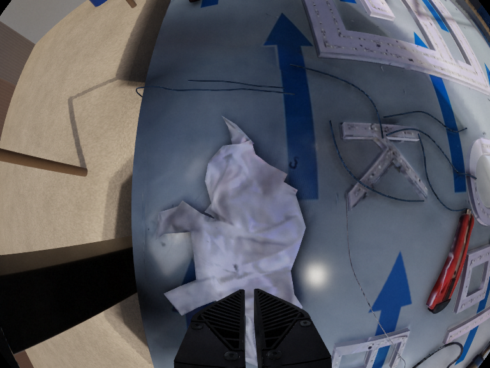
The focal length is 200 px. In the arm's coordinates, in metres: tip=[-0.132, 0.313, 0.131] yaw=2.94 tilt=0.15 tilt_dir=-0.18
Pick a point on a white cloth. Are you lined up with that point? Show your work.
White cloth: pixel (254, 197)
Where the gripper would land: (258, 276)
Gap right in the picture ≈ -0.003 m
Gap up in the picture ≈ 0.075 m
Picture right, in the arm's axes = (cos(yaw), sin(yaw)) = (cos(2.94), sin(2.94)) = (-0.980, 0.200)
Picture up, in the arm's axes = (-sin(yaw), cos(yaw)) = (-0.200, -0.980)
Move = gap right × picture right + gap up × picture up = -0.003 × (-0.980, 0.200) + 0.075 × (-0.200, -0.980) = (-0.012, -0.074) m
Goal = tip + move = (-0.132, 0.313) + (-0.012, -0.074) = (-0.144, 0.239) m
Length of the move = √((-0.012)² + (-0.074)²) = 0.075 m
Lined up (within 0.02 m)? 0.075 ≥ 0.02, so no
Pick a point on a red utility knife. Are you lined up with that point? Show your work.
Red utility knife: pixel (448, 285)
Where the gripper would land: (258, 276)
Gap right in the picture ≈ 0.253 m
Gap up in the picture ≈ -0.048 m
Picture right, in the arm's axes = (cos(yaw), sin(yaw)) = (cos(2.94), sin(2.94)) = (-0.980, 0.200)
Picture up, in the arm's axes = (-sin(yaw), cos(yaw)) = (-0.200, -0.980)
Move = gap right × picture right + gap up × picture up = 0.253 × (-0.980, 0.200) + (-0.048) × (-0.200, -0.980) = (-0.238, 0.098) m
Goal = tip + move = (-0.132, 0.313) + (-0.238, 0.098) = (-0.370, 0.411) m
Length of the move = √((-0.238)² + 0.098²) = 0.257 m
Lined up (within 0.02 m)? 0.257 ≥ 0.02, so no
